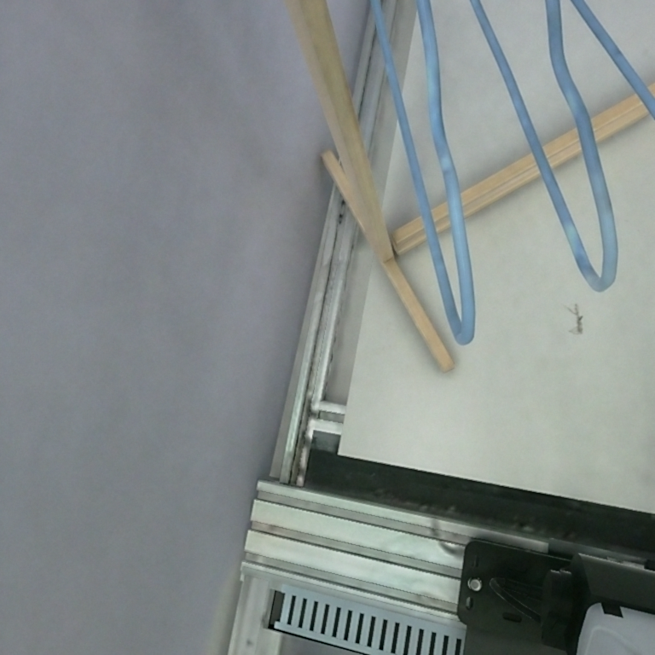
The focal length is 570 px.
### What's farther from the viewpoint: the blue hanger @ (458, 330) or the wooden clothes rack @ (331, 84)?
The wooden clothes rack

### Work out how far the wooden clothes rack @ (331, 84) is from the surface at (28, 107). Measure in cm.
15.0 centimeters

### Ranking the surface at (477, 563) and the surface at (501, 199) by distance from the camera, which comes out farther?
The surface at (501, 199)

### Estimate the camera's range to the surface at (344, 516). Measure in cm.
56.7 centimeters

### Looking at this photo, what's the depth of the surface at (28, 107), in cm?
24.2 centimeters

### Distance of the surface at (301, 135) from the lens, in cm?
56.8 centimeters

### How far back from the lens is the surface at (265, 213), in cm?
51.1 centimeters

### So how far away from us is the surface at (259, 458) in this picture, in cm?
59.9 centimeters

